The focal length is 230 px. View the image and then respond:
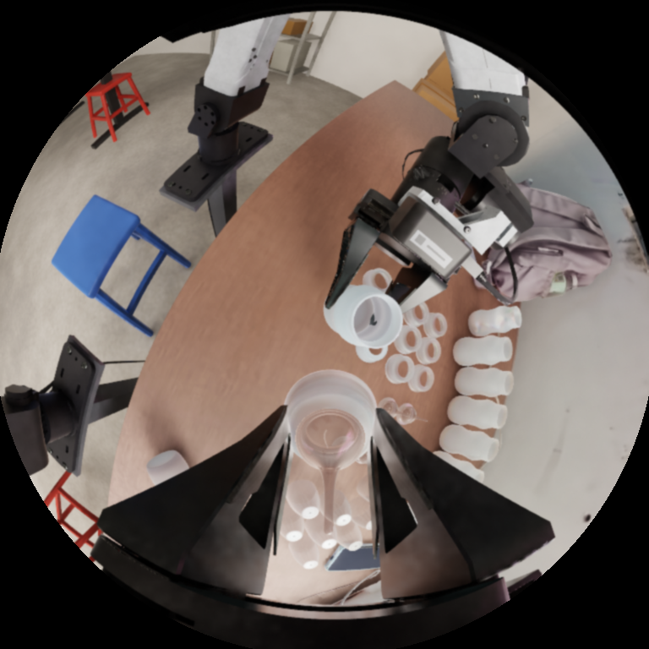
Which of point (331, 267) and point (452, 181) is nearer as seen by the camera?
point (452, 181)

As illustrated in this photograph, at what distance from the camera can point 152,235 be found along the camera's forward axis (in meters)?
0.575

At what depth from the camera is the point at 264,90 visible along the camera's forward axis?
0.554 ft

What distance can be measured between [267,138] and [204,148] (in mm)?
133

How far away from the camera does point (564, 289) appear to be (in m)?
0.316

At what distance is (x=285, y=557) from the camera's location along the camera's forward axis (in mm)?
226

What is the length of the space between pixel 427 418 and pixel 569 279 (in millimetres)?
487

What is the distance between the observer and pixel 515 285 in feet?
0.514

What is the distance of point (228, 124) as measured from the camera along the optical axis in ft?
0.591

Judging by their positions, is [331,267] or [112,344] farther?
[112,344]

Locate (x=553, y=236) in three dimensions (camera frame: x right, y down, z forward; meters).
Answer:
(0.502, -0.194, 0.295)

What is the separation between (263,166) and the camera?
1090mm

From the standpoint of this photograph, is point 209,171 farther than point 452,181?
Yes

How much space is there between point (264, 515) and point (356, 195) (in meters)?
0.412

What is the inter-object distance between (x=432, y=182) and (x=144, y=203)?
138.6cm

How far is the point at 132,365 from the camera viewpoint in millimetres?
770

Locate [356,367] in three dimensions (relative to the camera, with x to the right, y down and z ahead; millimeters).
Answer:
(43, 58, 304)
